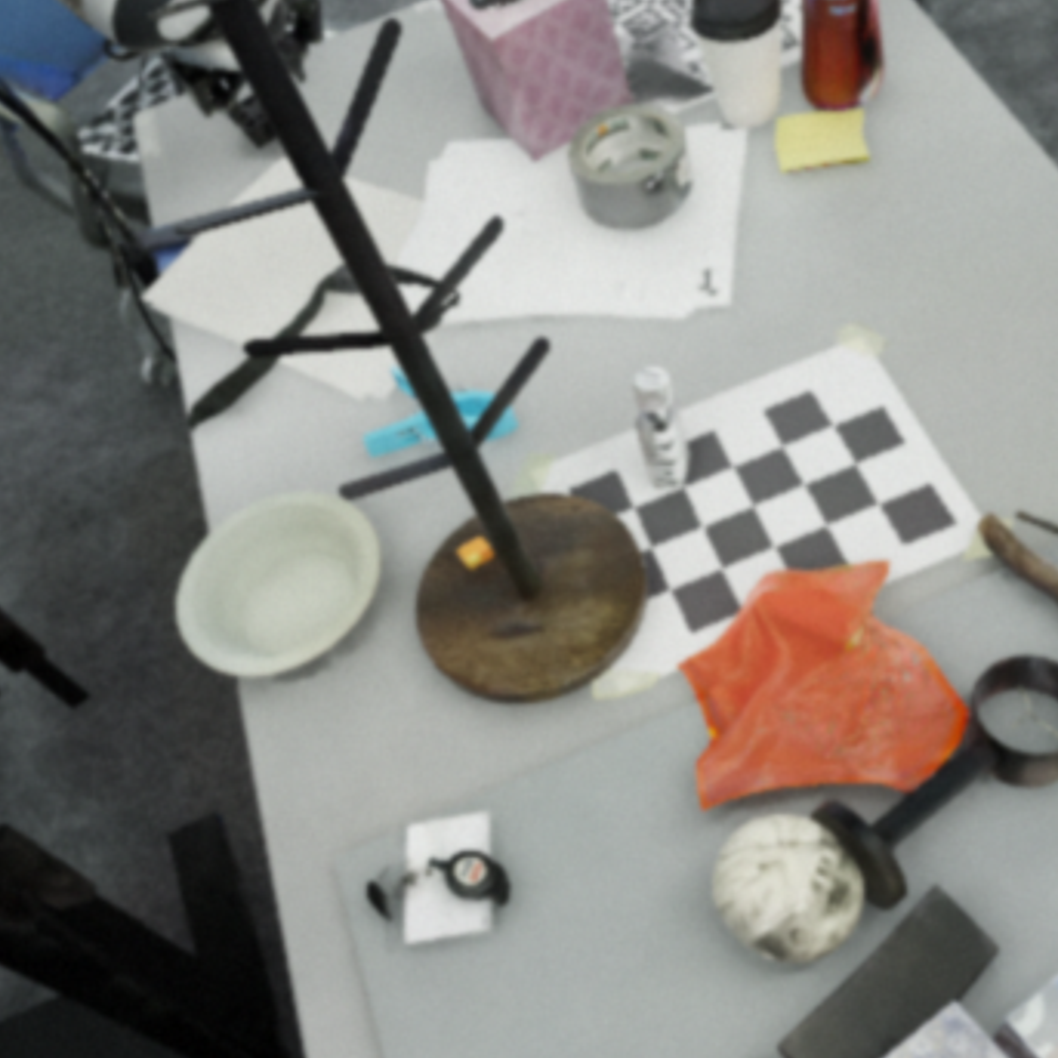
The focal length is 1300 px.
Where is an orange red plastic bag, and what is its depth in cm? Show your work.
Position in the image: (815, 714)
Edge pixels: (697, 694), (939, 669)
Size in the image = sqrt((939 - 697)^2 + (694 - 669)^2) = 243 px
Actual size ≈ 16.0 cm
Depth = focal length * actual size / size in the image = 1300 * 16.0 / 243 = 85.6 cm
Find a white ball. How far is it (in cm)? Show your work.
Position in the image: (781, 902)
Edge pixels: (713, 888), (862, 888)
Size in the image = 862 - 713 = 149 px
Actual size ≈ 8.5 cm
Depth = focal length * actual size / size in the image = 1300 * 8.5 / 149 = 74.2 cm
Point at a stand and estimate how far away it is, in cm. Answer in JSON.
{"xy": [575, 581], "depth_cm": 92.9}
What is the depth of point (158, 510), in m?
2.096
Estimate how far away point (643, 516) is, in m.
0.966
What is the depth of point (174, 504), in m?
2.097
